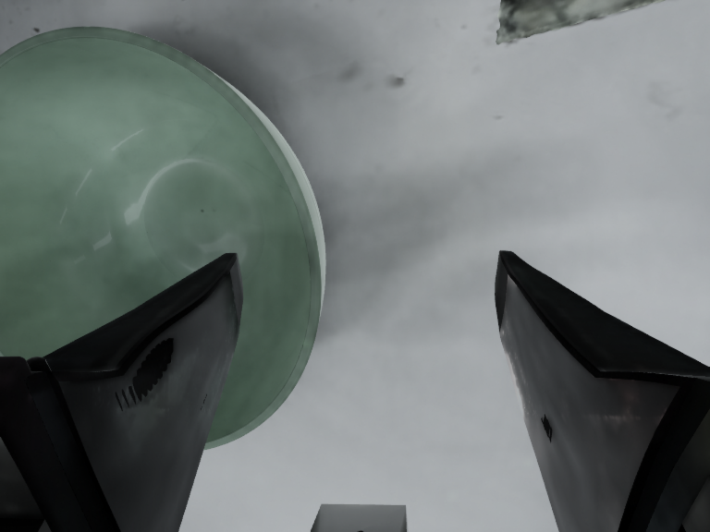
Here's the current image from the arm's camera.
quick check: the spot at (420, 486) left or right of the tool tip right
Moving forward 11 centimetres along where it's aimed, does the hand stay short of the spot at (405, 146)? no
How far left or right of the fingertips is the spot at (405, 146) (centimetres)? 1.2 centimetres to the right
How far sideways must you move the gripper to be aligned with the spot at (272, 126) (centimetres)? 2.8 centimetres to the left
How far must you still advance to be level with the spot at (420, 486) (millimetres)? 31 millimetres
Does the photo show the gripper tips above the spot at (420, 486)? yes
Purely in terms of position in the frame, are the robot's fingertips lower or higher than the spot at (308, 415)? higher
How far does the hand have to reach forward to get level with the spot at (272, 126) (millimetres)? 34 millimetres
